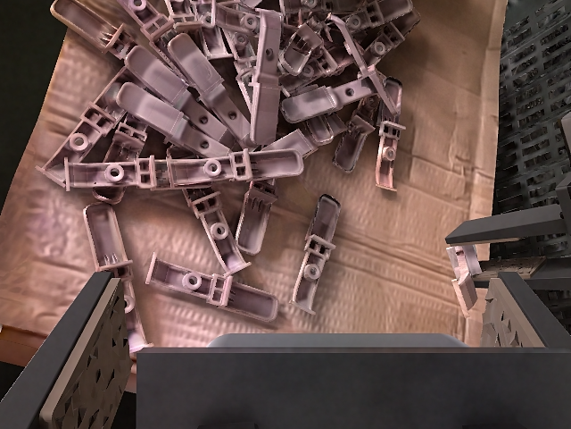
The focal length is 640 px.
What is the current distance between the fingertips and the loose clip near (x=237, y=298)? Reply in plain English. 312mm from the fingertips.
How far past the fingertips, in the pointing direction, is the mauve clip near (x=462, y=261)? Reply in plain English. 202mm or so.
Fingertips to point (x=108, y=188), what's the distance? Reply in plain English. Point (x=108, y=188) is 308mm away.
Which way must you shift to be aligned with the mauve clip near (x=462, y=261): left or right? Reply in plain English. Right, no doubt.
Robot self-check: advance 700mm in gripper direction; still short of point (x=49, y=149)? (Y/N) N.
In this wrist-cam shot, is point (x=124, y=91) right of the fingers? (Y/N) N.
In this picture, point (x=49, y=149) is left of the gripper or right? Reply in plain English. Confirmed: left.
